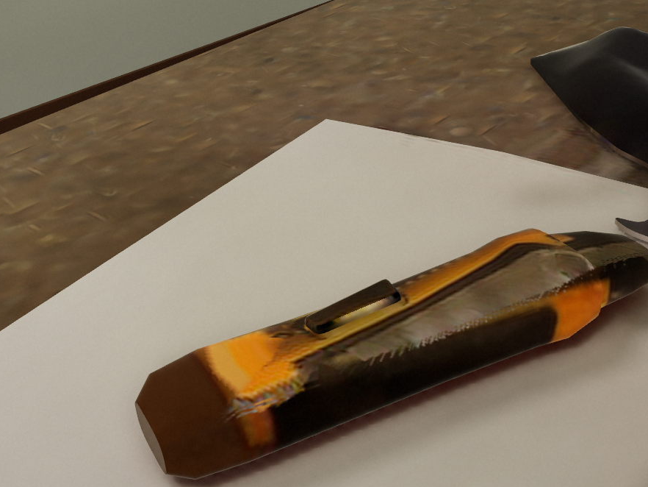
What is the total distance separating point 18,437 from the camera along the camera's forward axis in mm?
250

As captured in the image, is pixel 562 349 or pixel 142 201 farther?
pixel 142 201

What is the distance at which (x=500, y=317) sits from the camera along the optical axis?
9.80 inches

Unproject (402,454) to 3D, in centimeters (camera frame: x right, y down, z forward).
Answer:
(2.0, 5.3, 23.3)

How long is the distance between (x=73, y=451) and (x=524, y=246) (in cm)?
13.8

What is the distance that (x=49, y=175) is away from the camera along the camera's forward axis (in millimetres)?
400

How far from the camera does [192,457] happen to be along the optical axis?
0.219 meters

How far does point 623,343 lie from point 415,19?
0.337 metres

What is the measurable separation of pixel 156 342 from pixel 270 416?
72 mm

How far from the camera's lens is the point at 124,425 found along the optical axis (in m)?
0.251

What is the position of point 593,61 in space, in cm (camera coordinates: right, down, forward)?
(12.5, -8.4, 43.0)

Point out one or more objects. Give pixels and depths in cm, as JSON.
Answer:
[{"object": "orange black utility knife", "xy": [509, 303], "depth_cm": 25.1}]

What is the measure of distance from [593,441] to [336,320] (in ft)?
0.235

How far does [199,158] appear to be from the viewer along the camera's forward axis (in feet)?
1.325

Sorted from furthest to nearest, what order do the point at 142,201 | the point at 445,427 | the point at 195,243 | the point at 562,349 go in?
the point at 142,201, the point at 195,243, the point at 562,349, the point at 445,427

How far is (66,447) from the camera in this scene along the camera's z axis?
0.804 feet

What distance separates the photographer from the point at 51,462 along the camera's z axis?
0.789ft

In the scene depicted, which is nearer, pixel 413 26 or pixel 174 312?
pixel 174 312
